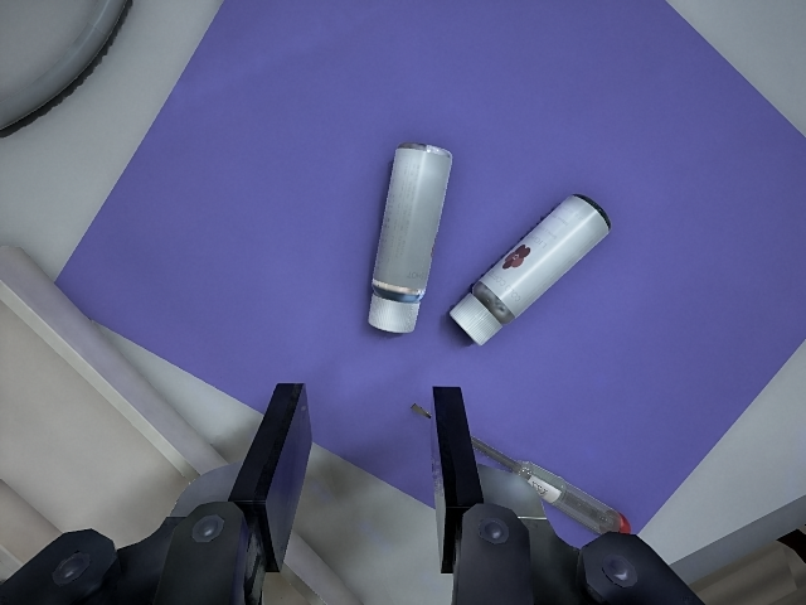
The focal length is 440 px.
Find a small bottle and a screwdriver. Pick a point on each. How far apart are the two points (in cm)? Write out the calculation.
Small bottle: pixel (423, 214), depth ≈ 17.7 cm
Screwdriver: pixel (587, 504), depth ≈ 22.8 cm
Offset across the image ≈ 16.5 cm
Depth offset = 22.8 - 17.7 = 5.1 cm
Total distance = sqrt(offset across the image^2 + depth offset^2) = sqrt(16.5^2 + 5.1^2) = 17.3 cm
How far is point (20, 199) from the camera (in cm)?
18.3
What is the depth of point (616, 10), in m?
0.191
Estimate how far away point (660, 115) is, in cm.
20.3
